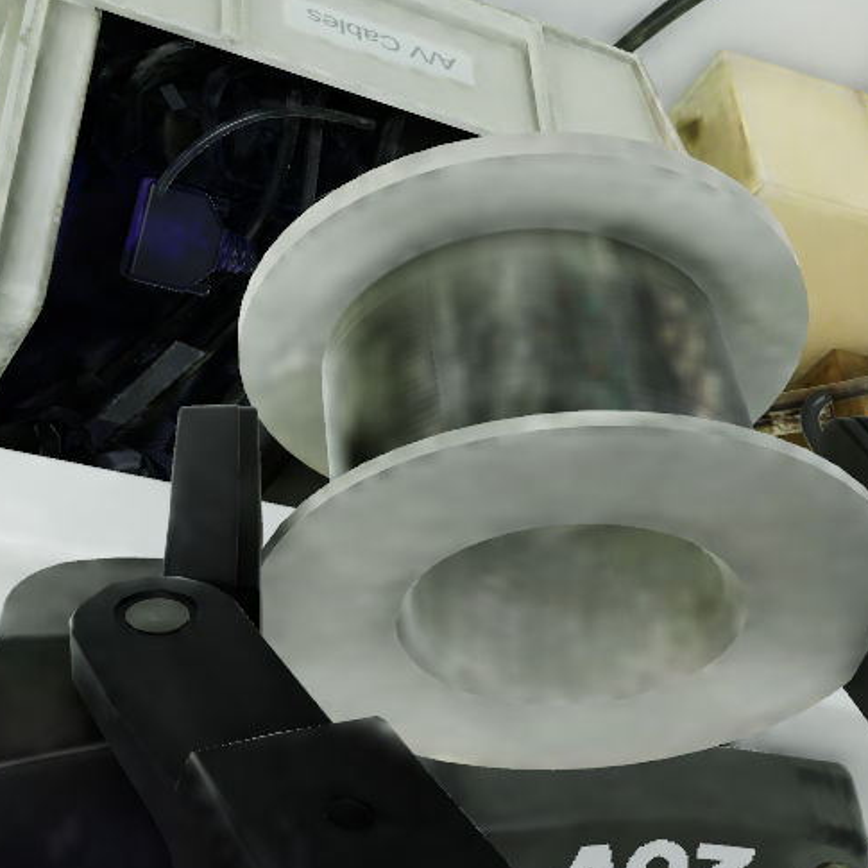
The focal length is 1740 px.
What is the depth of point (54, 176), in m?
0.444
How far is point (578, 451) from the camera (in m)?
0.126
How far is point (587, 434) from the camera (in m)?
0.124
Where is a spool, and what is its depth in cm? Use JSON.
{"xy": [444, 589], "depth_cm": 15.8}
